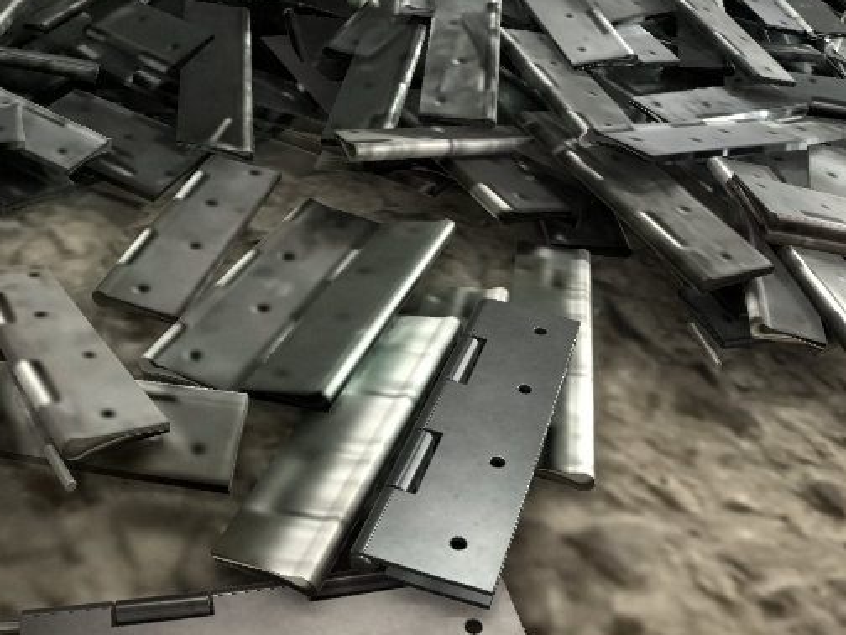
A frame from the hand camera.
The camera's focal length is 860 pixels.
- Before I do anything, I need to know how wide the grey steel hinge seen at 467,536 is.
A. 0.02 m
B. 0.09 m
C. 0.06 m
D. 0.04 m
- D.
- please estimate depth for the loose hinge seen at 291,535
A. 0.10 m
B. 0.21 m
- B.
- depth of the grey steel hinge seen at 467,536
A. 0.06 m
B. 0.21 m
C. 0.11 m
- B.
